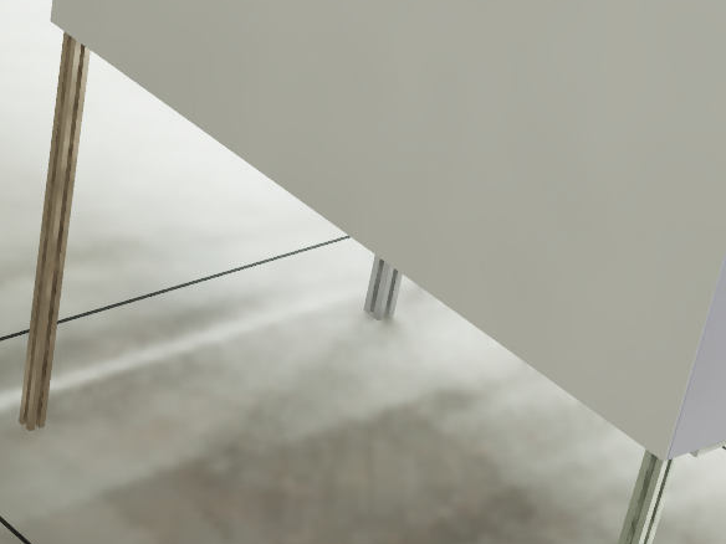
Prompt: Check: the spot at pixel (21, 71) nearer than 12 metres to camera? Answer yes or no.
Response: yes

Prompt: Check: the spot at pixel (30, 390) nearer than 5 metres to camera? Answer yes or no.
Response: yes

Prompt: Check: the spot at pixel (482, 86) nearer than 6 metres to camera? Answer yes or no.
Response: yes

Prompt: Check: the spot at pixel (586, 167) nearer than 5.4 metres to camera? Answer yes or no.
Response: yes

Prompt: Check: the spot at pixel (18, 375) nearer than 2.2 metres to camera? Answer yes or no.
Response: no

Prompt: Check: the spot at pixel (167, 199) nearer than 3.3 metres to camera? Answer yes or no.
Response: no

Prompt: For this image, determine the depth of the spot at pixel (138, 266). Round it. Answer in a sentence.
Response: The spot at pixel (138, 266) appears at a camera distance of 4.4 metres.

